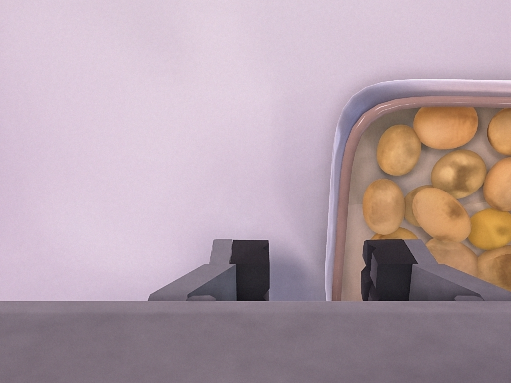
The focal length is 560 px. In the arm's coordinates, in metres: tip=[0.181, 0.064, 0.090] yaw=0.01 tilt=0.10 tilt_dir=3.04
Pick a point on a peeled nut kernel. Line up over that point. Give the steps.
Peeled nut kernel: pixel (380, 218)
Going straight down, the gripper lands at: (314, 195)
Error right in the picture ~ 0.021 m
Error up in the picture ~ 0.000 m
Picture right, in the arm's axes = (cos(yaw), sin(yaw)) = (cos(0.01), sin(0.01)) = (1.000, 0.010)
Picture up, in the arm's axes = (-sin(yaw), cos(yaw)) = (-0.010, 1.000)
Move = error right * picture right + error up * picture up = 0.021 * (1.000, 0.010) + 0.000 * (-0.010, 1.000) = (0.021, 0.000) m
Goal = tip + move = (0.181, 0.064) + (0.021, 0.000) = (0.202, 0.064) m
Length of the move = sqrt(0.021**2 + 0.000**2) = 0.021 m
Lined up already (within 0.02 m)? 0.021 >= 0.02, so no
